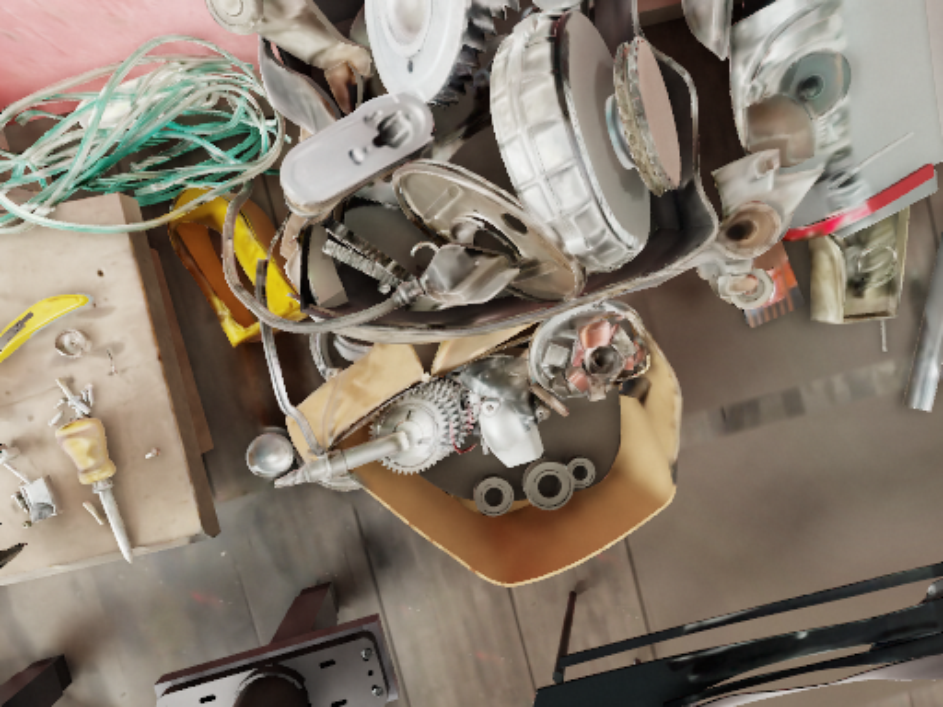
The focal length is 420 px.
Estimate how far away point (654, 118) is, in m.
0.258
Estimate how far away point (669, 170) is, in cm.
27.1
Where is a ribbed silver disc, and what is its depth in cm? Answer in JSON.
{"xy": [571, 87], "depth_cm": 23.6}
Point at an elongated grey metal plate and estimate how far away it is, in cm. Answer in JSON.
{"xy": [347, 161], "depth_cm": 30.4}
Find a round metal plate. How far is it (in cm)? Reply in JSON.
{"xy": [448, 194], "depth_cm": 28.4}
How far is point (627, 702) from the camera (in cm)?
35.5
